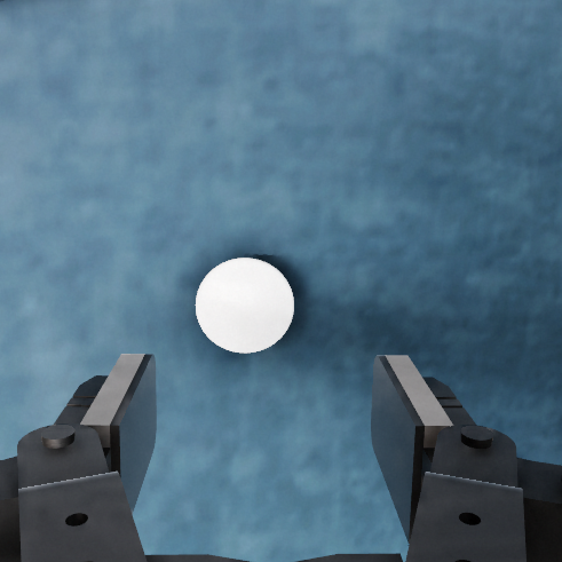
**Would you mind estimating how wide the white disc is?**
Something like 3 cm.

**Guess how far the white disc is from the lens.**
That's 19 cm.

